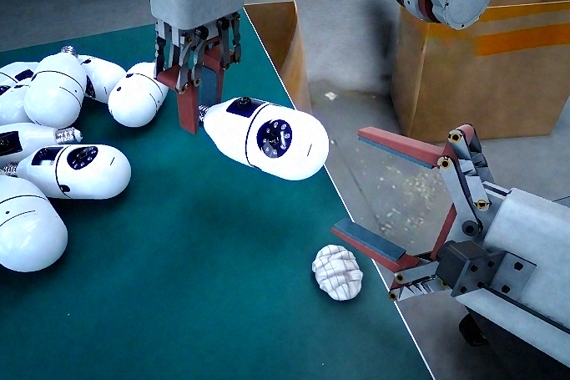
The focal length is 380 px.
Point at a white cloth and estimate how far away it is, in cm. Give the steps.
Location: (343, 285)
Endpoints: (324, 246), (350, 298)
Span in the image = sqrt((350 - 324)^2 + (298 - 246)^2) = 58 px
Physical span ≈ 5.7 cm
Depth = focal length * physical span / span in the image = 380 * 5.7 / 58 = 37.3 cm
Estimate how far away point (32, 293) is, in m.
0.385
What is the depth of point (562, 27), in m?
1.208
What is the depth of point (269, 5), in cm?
132.5
